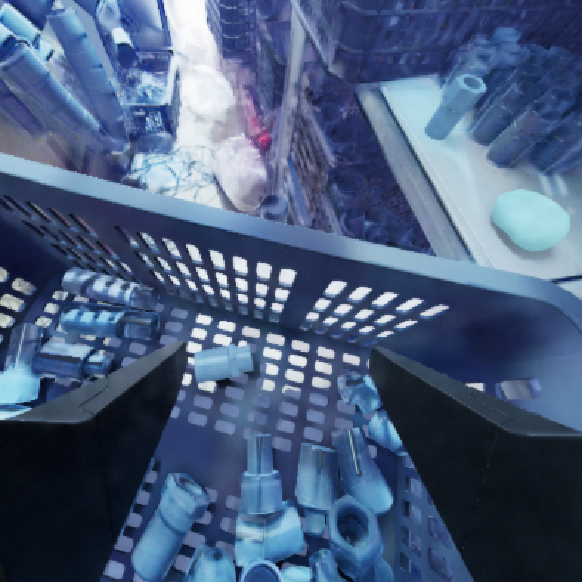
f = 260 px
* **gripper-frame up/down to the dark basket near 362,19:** up 26.6 cm
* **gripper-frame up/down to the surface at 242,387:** down 12.2 cm
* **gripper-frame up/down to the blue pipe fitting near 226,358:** down 8.2 cm
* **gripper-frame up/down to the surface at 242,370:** down 9.6 cm
